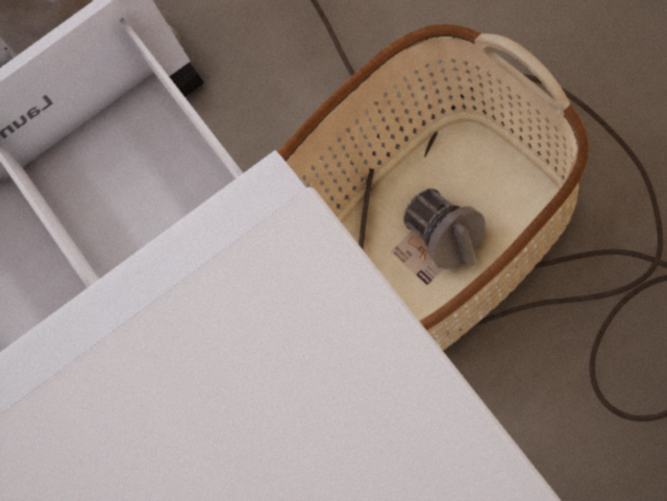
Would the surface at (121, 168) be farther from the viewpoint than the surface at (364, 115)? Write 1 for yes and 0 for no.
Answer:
0
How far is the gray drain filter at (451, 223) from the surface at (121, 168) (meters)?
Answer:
0.74 metres
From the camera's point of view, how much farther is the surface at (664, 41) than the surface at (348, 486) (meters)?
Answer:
0.99 metres
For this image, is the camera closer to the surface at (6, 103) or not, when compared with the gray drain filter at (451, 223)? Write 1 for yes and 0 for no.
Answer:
1
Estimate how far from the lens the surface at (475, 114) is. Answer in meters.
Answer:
1.66 metres
